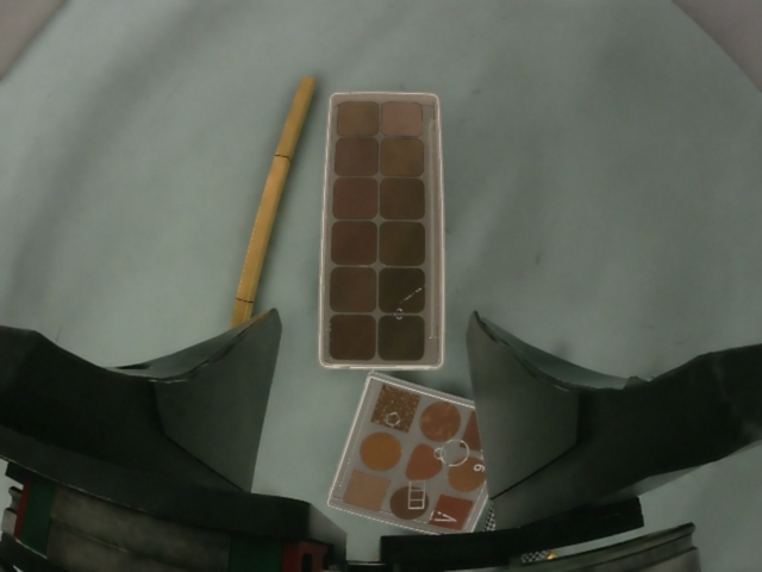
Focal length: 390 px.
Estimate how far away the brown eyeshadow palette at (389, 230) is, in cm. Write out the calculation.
Physical size ≈ 5.2 cm
Edge pixels: (320, 230), (444, 230)
Apparent size = 444 − 320 = 124 px
Depth = focal length × physical size / apparent size = 390 × 5.2 / 124 = 16.4 cm
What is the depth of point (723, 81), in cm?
18.2
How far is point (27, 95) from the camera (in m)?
0.18
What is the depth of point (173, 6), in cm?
18.6
